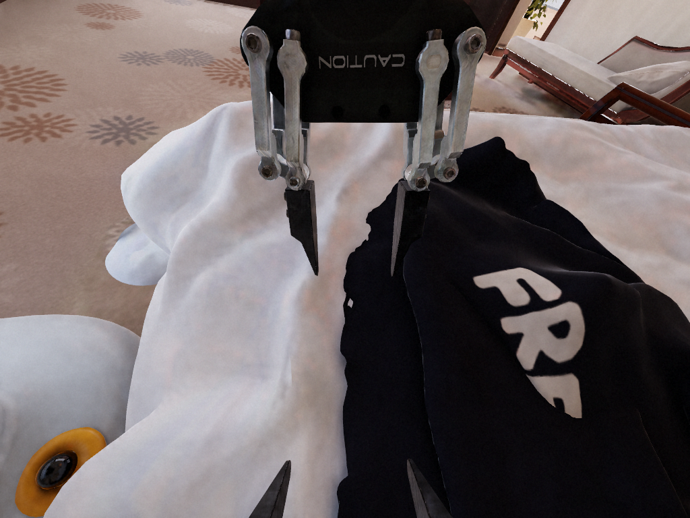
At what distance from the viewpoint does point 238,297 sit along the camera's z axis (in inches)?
7.91

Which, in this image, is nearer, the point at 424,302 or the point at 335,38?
the point at 335,38

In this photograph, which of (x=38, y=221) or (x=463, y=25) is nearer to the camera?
(x=463, y=25)

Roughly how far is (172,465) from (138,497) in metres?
0.015

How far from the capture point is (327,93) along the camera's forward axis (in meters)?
0.098

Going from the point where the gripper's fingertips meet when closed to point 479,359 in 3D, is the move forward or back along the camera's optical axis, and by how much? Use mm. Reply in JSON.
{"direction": "forward", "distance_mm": 61}

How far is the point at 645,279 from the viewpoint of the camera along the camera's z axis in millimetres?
273

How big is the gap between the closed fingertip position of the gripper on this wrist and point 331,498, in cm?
5.3

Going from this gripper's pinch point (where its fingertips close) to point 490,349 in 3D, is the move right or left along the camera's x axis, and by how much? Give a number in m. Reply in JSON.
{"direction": "right", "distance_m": 0.105}

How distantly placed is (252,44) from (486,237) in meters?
0.240

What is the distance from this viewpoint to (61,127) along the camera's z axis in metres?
1.144

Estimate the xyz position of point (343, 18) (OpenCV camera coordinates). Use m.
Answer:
(0.000, -0.087, 0.087)

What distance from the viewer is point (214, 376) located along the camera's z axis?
0.603ft

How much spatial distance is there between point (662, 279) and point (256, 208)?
18.66 inches

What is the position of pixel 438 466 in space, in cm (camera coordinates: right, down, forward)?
(5.5, 12.3, 14.3)

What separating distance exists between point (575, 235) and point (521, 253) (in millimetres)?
95

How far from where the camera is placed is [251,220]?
241 mm

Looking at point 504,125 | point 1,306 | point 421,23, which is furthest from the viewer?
point 1,306

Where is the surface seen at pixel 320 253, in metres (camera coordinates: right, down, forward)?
(-0.023, -0.005, 0.222)

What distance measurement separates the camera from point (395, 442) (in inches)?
5.84

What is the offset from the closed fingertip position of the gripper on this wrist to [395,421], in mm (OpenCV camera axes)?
(31, 17, 50)

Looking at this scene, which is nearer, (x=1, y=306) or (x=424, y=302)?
(x=424, y=302)

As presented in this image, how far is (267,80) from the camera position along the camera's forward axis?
0.093m

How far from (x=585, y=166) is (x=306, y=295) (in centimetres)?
53.3

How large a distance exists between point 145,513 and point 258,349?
9.7 centimetres

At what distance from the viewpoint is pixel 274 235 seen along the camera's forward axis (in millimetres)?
233

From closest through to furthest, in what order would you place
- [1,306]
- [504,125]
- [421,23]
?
[421,23], [504,125], [1,306]
